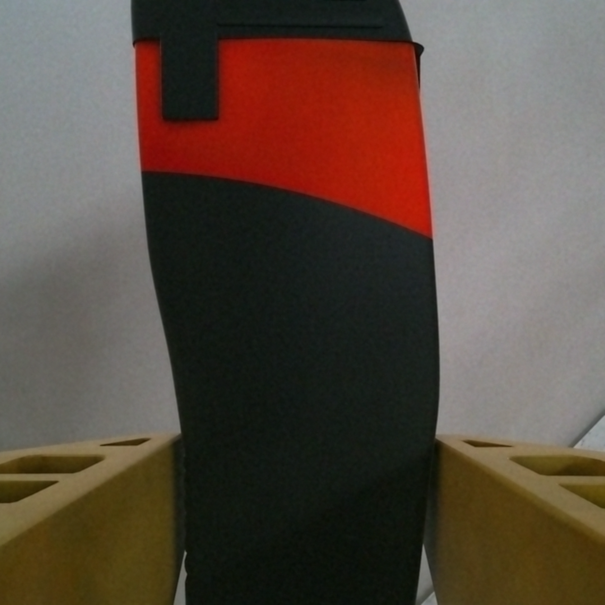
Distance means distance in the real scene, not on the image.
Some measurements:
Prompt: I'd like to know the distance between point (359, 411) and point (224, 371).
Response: Roughly 1.9cm

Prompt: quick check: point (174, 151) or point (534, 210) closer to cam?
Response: Point (174, 151)

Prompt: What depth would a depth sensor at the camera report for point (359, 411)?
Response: Roughly 7.1cm

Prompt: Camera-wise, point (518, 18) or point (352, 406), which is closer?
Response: Point (352, 406)

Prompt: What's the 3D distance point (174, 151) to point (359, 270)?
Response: Roughly 2.9cm

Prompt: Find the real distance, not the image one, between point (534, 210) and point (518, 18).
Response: Roughly 10.1cm

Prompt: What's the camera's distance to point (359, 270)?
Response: Roughly 7.0cm

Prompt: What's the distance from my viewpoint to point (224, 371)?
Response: Roughly 7.1cm

